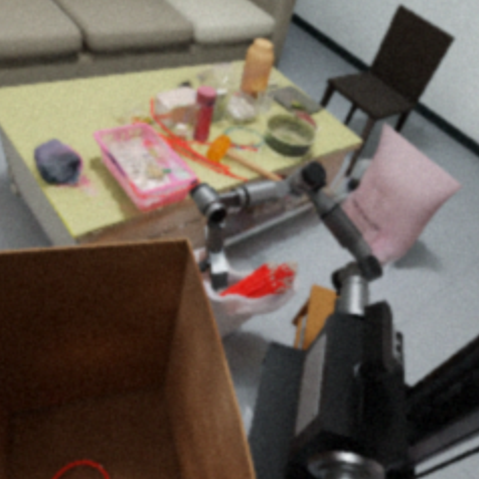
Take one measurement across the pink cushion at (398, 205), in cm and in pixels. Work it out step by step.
Real size ≈ 41.8 cm
Edge pixels: (362, 175), (424, 227)
Apparent size = √((424 − 362)² + (227 − 175)²) = 81 px
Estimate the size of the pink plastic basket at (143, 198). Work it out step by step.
Real size ≈ 34.0 cm
Edge pixels: (115, 127), (176, 203)
Apparent size = √((176 − 115)² + (203 − 127)²) = 97 px
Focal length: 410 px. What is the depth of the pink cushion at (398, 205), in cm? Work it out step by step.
Distance = focal length × real size / apparent size = 410 × 41.8 / 81 = 211.6 cm
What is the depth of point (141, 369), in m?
1.322
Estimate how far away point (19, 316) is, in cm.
93.0
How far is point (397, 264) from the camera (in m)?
2.225
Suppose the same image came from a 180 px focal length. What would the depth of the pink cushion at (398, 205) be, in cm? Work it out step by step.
Distance = focal length × real size / apparent size = 180 × 41.8 / 81 = 92.9 cm
